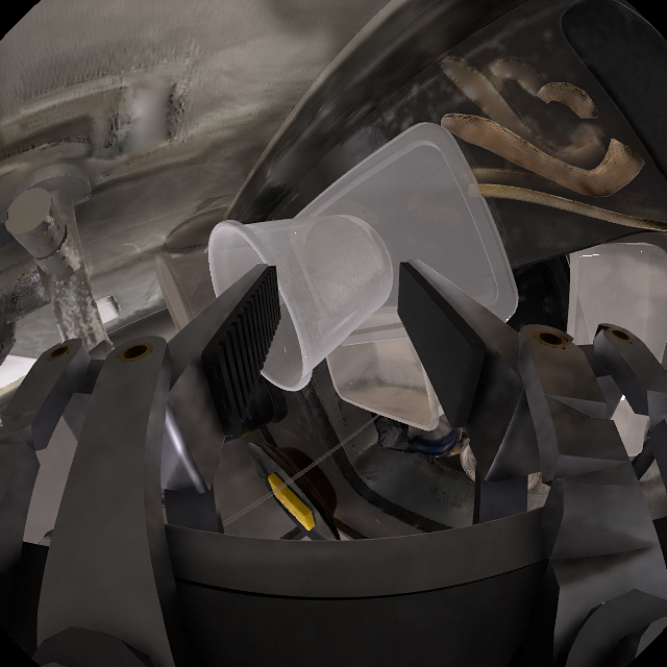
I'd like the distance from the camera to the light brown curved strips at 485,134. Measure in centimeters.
10.8 cm.
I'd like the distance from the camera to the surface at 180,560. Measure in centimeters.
1.8 cm.
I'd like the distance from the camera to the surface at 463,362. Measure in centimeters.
5.3 cm.
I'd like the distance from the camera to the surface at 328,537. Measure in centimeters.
47.1 cm.
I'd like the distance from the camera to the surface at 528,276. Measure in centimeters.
22.2 cm.
